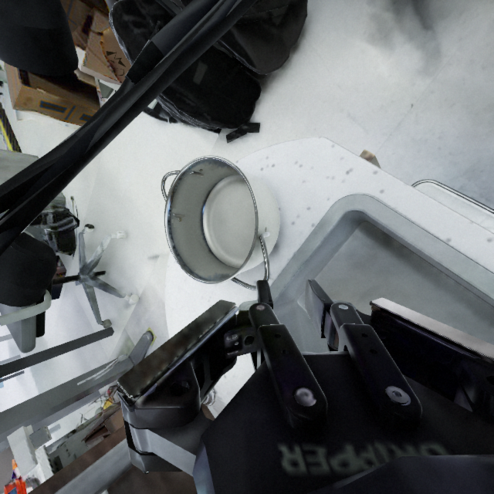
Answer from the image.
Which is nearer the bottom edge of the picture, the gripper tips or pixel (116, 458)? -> Pixel (116, 458)
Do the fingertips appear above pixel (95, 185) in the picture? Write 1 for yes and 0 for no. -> 0
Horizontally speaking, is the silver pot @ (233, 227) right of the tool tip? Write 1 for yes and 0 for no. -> 0
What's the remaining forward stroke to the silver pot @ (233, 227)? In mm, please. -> 140 millimeters
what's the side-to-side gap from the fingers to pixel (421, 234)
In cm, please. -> Right 11.3 centimeters
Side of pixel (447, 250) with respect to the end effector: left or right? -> Right
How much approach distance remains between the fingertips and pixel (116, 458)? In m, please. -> 0.026 meters
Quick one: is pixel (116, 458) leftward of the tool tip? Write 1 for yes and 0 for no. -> 1
